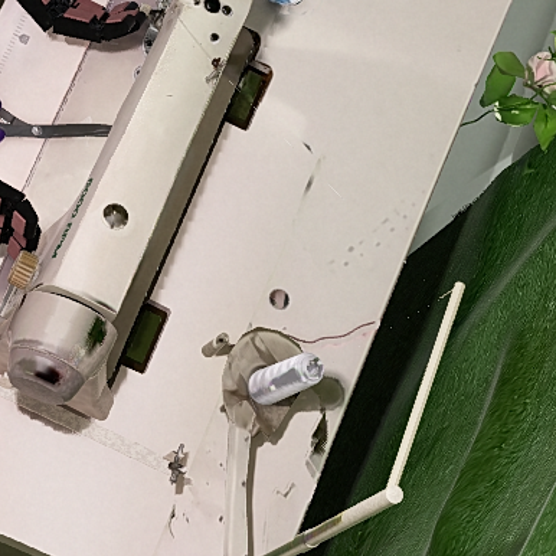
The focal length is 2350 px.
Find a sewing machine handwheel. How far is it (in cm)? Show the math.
Pixel: (49, 372)
Edge pixels: (8, 360), (76, 393)
Apparent size = √((76 − 8)² + (393 − 360)²) = 76 px
Actual size ≈ 7.8 cm
Depth = focal length × actual size / apparent size = 2350 × 7.8 / 76 = 241.2 cm
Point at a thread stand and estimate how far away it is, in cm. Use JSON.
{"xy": [267, 342], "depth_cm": 264.8}
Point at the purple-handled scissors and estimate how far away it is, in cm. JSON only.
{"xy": [15, 126], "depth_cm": 267.6}
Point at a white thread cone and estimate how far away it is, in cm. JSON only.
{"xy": [283, 386], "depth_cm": 256.9}
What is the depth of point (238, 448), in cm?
259.9
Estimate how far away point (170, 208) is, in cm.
270.2
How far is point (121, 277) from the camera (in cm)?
244.3
